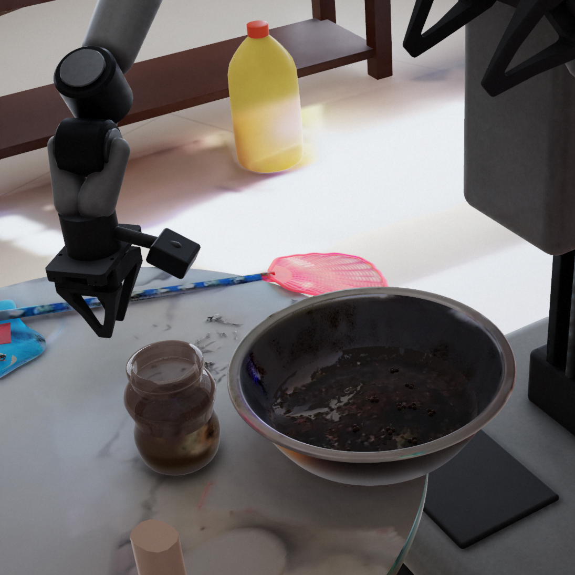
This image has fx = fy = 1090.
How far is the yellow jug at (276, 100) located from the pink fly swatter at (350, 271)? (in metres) 1.18 metres
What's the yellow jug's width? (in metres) 0.16 metres
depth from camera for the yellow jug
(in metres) 2.43 metres
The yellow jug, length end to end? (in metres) 0.34 metres
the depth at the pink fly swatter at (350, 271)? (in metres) 1.35 metres
